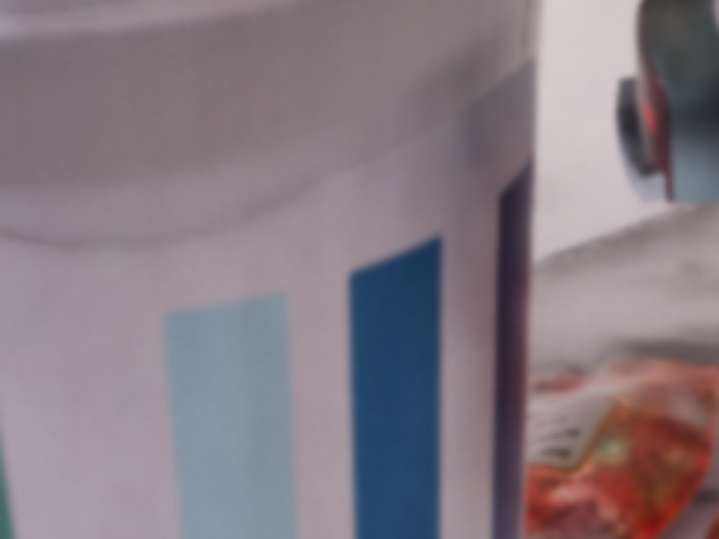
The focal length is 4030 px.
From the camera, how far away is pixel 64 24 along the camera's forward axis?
32.2 cm

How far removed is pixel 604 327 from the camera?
1.721ft

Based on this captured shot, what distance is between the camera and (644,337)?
1.709ft

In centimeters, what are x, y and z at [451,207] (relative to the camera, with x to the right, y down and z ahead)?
(0.8, -0.5, 34.9)

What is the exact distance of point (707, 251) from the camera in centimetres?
54.6

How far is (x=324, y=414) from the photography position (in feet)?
1.138

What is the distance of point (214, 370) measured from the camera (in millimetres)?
341

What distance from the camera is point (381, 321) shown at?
13.65 inches

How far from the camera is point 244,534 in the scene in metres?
0.349

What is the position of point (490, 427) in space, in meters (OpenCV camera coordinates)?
(0.012, 0.014, 0.366)

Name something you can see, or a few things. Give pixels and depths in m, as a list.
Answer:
- striped cup [314, 434]: 0.347 m

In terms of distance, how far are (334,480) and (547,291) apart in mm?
189

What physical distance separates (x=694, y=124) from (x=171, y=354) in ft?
0.159
